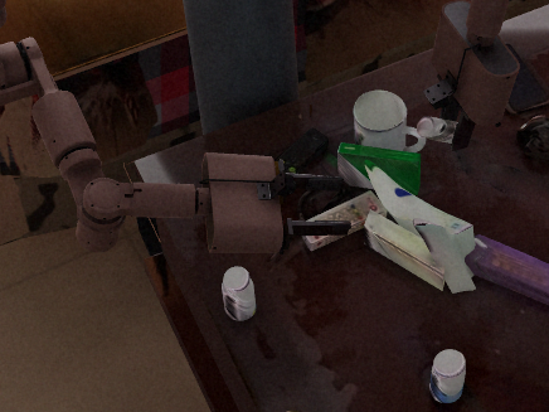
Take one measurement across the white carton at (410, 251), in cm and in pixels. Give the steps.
Actual span ≈ 14.0 cm
Endpoints: (365, 224), (444, 272)
Span in the image = √((444 − 365)² + (272 − 224)²) = 92 px
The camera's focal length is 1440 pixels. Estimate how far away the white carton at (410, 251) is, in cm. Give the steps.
Distance = focal length × actual span ÷ span in the image = 1440 × 14.0 ÷ 92 = 219.1 cm
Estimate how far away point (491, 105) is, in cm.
189.0
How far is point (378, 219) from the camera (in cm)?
213.6
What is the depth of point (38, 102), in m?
2.027
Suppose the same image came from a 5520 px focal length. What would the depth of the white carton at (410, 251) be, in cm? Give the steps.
Distance = focal length × actual span ÷ span in the image = 5520 × 14.0 ÷ 92 = 840.0 cm
